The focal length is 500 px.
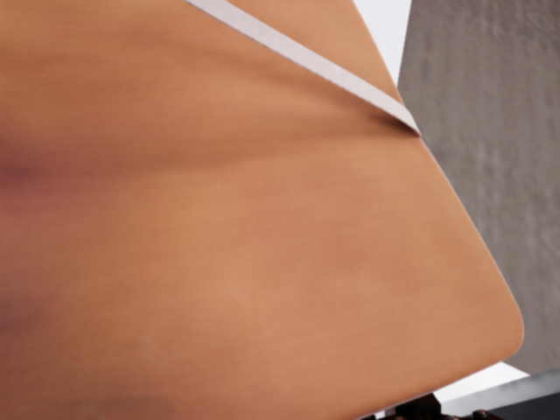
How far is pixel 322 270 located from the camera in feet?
0.512

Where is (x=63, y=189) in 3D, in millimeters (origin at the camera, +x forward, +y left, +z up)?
(144, 62, 6)

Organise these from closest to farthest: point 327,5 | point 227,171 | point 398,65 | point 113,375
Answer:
point 113,375 → point 227,171 → point 327,5 → point 398,65

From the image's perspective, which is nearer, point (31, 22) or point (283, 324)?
point (283, 324)

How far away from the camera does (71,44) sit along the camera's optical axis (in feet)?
0.582

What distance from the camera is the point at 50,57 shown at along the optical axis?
0.171 m

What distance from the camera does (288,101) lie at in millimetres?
193

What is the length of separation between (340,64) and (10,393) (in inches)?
6.54

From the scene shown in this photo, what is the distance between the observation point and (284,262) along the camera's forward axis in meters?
0.154

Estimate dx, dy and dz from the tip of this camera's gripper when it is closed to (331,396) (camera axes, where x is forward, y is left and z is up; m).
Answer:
(-0.050, 0.032, 0.020)

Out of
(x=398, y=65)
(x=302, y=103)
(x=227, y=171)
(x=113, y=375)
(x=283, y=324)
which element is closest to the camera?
(x=113, y=375)

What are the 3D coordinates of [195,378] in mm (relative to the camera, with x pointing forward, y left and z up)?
(130, 22, -44)

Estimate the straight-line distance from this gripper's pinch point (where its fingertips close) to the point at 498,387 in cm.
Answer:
50.8

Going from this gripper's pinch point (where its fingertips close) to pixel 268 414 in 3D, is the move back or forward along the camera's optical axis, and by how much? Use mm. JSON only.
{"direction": "back", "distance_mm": 58}

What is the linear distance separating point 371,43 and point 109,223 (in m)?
0.144

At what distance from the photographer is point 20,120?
0.153 meters

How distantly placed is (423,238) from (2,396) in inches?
5.28

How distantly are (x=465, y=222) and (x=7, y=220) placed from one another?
152 mm

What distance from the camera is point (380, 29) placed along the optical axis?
50.1 centimetres

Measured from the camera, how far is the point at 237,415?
0.426 feet

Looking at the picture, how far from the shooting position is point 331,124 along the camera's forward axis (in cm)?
19.6

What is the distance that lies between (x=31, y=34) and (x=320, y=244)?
0.406ft

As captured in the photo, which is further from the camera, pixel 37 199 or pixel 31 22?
pixel 31 22

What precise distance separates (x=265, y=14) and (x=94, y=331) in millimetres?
151

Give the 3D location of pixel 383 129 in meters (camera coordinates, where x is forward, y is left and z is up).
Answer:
(0.206, -0.043, 0.033)

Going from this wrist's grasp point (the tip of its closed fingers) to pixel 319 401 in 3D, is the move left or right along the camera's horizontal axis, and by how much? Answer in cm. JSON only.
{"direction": "left", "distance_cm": 3.5}

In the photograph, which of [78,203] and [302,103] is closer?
[78,203]
